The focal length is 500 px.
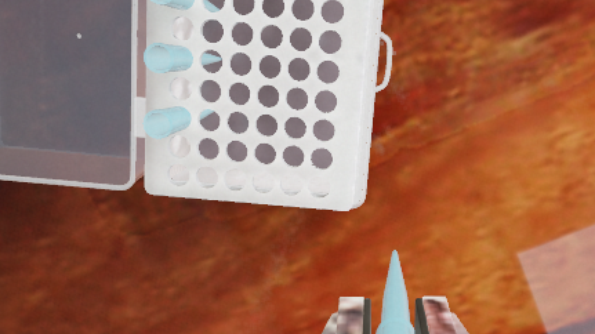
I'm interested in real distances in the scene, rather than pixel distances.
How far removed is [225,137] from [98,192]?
105 millimetres

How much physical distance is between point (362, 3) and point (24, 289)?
0.737 feet

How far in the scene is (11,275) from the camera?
27.8cm

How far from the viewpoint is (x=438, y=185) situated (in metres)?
0.238

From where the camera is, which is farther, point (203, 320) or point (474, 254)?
point (203, 320)

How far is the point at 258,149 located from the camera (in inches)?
9.64

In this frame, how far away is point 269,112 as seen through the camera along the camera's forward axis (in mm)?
184

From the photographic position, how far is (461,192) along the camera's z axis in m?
0.237

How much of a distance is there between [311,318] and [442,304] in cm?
17.0

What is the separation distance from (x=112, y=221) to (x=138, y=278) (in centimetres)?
3.1

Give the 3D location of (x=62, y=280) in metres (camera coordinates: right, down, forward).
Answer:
(-0.116, 0.057, 0.275)

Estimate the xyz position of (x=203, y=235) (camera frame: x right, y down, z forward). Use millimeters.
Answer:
(-45, 34, 260)

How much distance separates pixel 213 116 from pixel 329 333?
16.5 cm

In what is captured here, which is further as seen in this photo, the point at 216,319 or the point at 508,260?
the point at 216,319

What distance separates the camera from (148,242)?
0.869 feet

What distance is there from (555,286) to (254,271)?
6.01 inches

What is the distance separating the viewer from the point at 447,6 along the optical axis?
0.221 m

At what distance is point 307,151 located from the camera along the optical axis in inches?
7.28

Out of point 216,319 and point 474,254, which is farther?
point 216,319

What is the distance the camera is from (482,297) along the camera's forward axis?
246 mm

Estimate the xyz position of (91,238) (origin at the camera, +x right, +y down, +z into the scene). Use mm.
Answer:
(-100, 35, 268)
